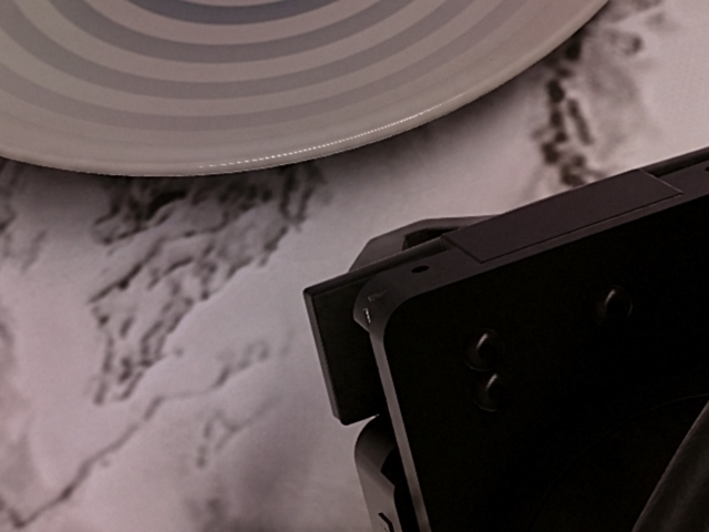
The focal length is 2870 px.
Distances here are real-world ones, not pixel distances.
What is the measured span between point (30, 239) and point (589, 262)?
19.9 centimetres

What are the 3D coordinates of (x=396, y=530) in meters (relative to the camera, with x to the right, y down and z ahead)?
(0.006, 0.037, 0.405)

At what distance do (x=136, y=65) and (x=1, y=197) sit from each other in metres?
0.040

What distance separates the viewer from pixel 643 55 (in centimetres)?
60.1

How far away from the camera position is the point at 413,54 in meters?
0.586

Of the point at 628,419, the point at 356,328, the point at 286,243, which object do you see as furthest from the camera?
the point at 286,243

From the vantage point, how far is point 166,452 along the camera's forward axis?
1.728 feet

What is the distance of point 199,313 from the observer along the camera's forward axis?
551 mm

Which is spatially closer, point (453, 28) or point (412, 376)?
point (412, 376)

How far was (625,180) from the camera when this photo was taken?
407 millimetres

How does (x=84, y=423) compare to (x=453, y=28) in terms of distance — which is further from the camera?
(x=453, y=28)

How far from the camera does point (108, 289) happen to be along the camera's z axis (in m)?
0.556

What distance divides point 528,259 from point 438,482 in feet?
0.108

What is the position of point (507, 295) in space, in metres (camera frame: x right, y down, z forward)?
(0.021, 0.004, 0.388)

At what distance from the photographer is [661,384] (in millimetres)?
395

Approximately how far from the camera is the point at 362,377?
416 mm

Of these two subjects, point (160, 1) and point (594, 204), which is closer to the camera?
point (594, 204)

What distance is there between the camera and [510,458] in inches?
15.53

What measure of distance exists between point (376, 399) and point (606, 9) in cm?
21.4

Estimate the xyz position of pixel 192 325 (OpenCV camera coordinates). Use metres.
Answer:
(-0.031, 0.011, 0.549)

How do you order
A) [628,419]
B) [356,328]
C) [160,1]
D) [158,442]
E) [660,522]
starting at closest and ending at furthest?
[660,522] < [628,419] < [356,328] < [158,442] < [160,1]

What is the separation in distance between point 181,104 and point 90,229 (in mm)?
32

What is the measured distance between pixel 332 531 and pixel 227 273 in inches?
2.66
